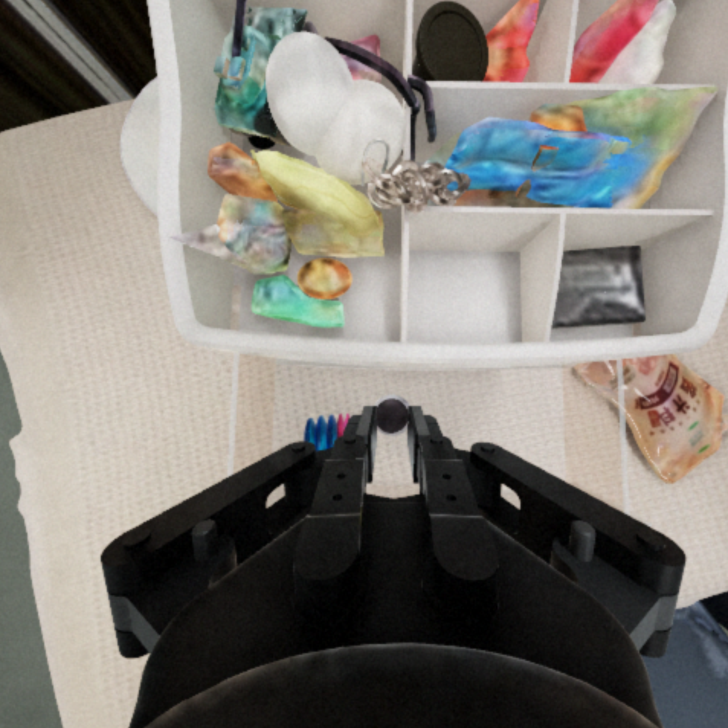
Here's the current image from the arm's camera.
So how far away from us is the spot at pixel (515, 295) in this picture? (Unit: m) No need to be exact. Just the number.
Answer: 0.13
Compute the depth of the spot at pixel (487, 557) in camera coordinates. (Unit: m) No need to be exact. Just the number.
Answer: 0.05
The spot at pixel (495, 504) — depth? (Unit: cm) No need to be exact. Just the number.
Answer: 10
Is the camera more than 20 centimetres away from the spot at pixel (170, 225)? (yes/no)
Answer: No
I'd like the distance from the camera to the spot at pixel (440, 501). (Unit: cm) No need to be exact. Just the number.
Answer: 7
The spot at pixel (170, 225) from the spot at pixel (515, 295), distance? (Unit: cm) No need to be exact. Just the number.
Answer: 14
